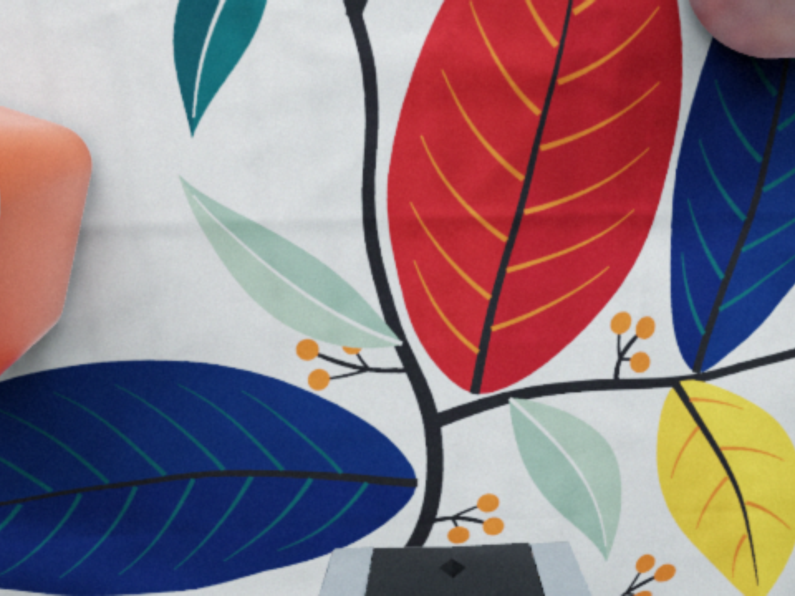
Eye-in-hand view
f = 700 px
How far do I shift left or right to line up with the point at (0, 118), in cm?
23.2 centimeters to the left
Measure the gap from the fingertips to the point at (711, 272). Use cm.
44.1 centimeters
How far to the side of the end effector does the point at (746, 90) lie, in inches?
7.8 inches to the right
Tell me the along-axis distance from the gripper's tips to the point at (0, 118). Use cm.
29.5 centimeters
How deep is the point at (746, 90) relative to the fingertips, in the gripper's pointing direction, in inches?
15.0 inches
